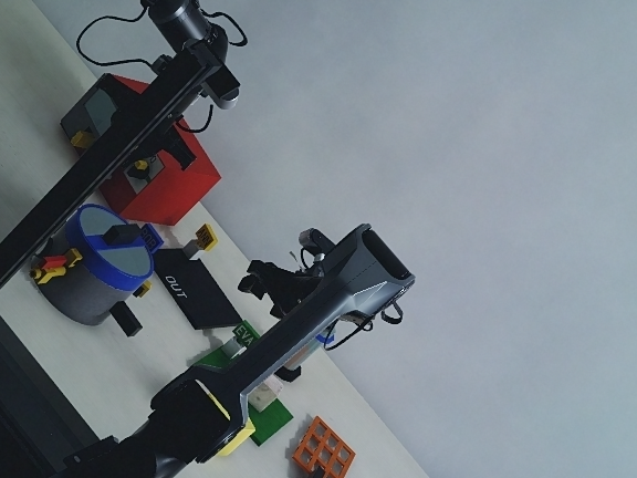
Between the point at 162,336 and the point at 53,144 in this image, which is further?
the point at 53,144

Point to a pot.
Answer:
(49, 270)

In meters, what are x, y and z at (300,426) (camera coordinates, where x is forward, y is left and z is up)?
(2.444, 0.027, -0.281)

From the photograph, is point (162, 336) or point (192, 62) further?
point (162, 336)

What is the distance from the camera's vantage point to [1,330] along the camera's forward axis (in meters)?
2.078

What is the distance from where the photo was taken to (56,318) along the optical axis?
216.6 centimetres

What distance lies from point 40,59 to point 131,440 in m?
0.954

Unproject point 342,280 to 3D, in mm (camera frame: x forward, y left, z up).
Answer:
(1917, -28, -49)

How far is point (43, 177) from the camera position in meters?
2.400

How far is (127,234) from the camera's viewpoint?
2.183 metres

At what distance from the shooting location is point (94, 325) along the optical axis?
2.218 meters

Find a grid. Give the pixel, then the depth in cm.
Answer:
(315,474), 231.6 cm

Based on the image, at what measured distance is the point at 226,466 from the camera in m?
2.218

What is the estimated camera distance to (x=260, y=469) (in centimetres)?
227.6

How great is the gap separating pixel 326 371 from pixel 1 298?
692 millimetres

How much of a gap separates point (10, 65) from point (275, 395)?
68.8 cm

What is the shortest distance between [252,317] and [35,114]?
462 mm

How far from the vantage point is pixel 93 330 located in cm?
221.1

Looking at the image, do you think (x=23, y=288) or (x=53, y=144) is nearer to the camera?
(x=23, y=288)

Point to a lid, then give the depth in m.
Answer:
[100,234], 2.185 m
